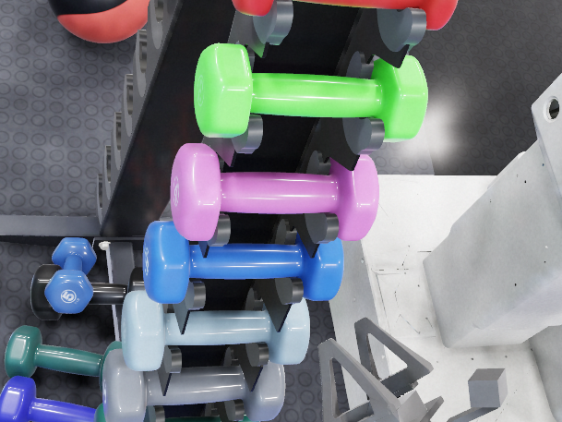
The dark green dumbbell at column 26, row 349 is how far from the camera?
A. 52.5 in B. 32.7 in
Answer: A.
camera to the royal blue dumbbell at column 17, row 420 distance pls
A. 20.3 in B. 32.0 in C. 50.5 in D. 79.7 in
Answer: C.
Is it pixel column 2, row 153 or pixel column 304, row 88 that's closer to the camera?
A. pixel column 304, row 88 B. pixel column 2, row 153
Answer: A.
